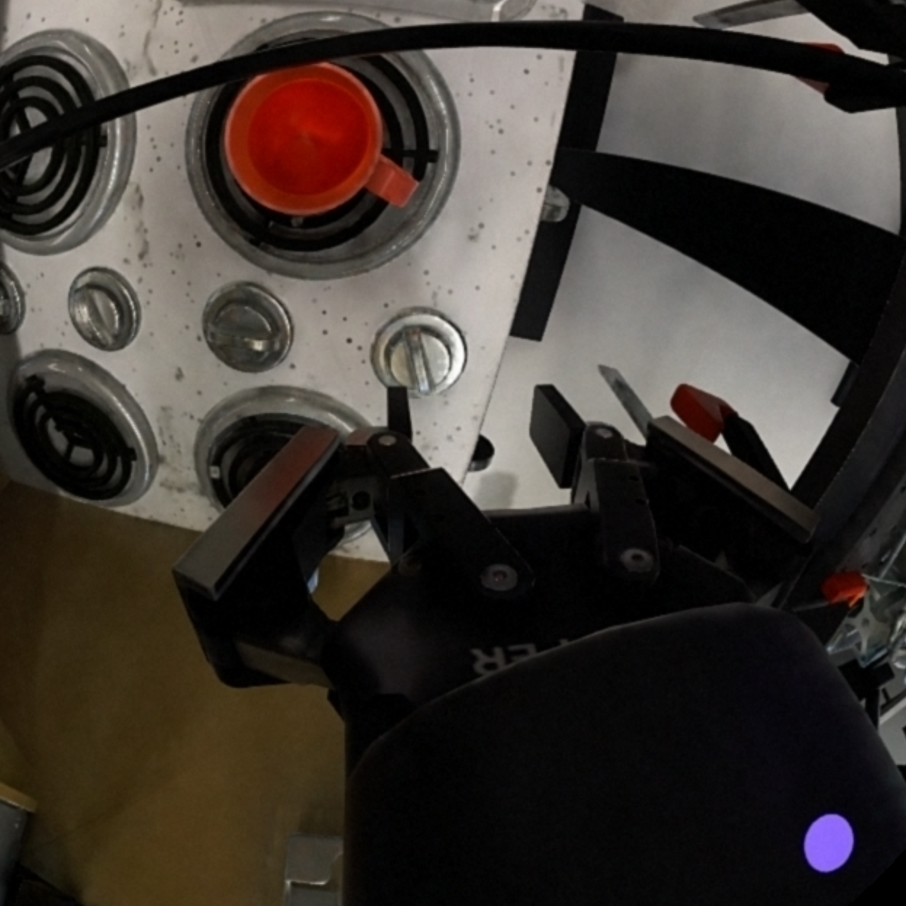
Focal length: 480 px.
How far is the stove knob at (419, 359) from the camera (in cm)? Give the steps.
Physical size ≈ 3.5 cm
Opposite edges: (392, 343), (447, 376)
Size in the image = √((447 − 392)² + (376 − 343)²) = 64 px
Distance from the camera = focal length × physical size / size in the image = 480 × 3.5 / 64 = 26.2 cm
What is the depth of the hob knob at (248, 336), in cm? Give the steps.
Physical size ≈ 3.5 cm
Opposite edges: (223, 309), (266, 357)
Size in the image = √((266 − 223)² + (357 − 309)²) = 64 px
Distance from the camera = focal length × physical size / size in the image = 480 × 3.5 / 64 = 26.2 cm
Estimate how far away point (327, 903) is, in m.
0.128
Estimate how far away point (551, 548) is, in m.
0.085
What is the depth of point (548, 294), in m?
0.789
